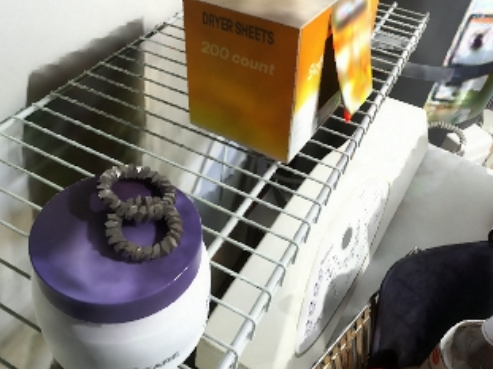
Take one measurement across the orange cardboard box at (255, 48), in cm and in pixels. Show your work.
Real size ≈ 17.2 cm
Edges: (185, 41), (370, 62)
Apparent size = √((370 - 185)² + (62 - 41)²) = 186 px
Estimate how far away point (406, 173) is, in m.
0.859
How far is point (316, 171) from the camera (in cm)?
66.3
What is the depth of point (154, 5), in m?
0.647
